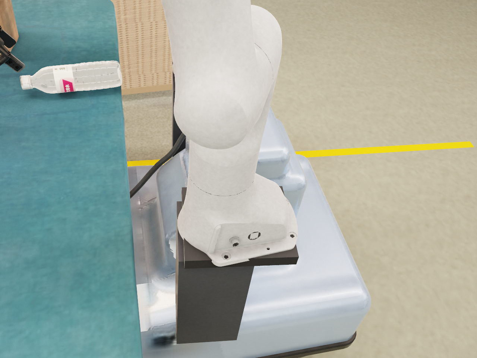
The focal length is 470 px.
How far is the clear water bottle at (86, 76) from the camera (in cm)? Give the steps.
Actual size ≈ 20.2 cm
Edges: (31, 81), (121, 73)
Apparent size = sqrt((121 - 31)^2 + (81 - 73)^2) = 90 px
Distance = focal length * actual size / apparent size = 470 * 20.2 / 90 = 105.5 cm
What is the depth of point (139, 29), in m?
2.075
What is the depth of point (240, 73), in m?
0.542
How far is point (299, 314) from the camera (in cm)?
118.4
